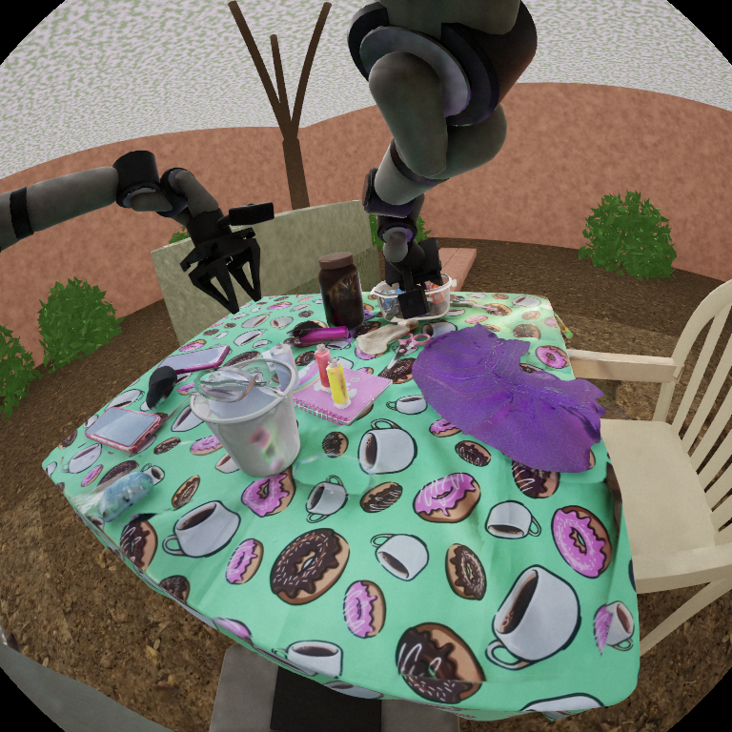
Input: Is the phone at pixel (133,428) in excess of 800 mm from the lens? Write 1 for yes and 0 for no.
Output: 0
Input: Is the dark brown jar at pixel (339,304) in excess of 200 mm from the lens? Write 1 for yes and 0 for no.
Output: 1
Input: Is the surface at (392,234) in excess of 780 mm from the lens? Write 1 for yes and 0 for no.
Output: 0
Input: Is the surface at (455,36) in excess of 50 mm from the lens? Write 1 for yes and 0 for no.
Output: 1
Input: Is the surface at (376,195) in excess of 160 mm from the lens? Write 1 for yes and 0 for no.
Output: 1
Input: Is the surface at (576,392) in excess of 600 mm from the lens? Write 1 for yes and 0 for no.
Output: 0
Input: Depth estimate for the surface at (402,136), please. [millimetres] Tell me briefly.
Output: About 149 mm.
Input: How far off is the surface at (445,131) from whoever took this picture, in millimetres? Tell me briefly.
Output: Estimated at 152 mm.
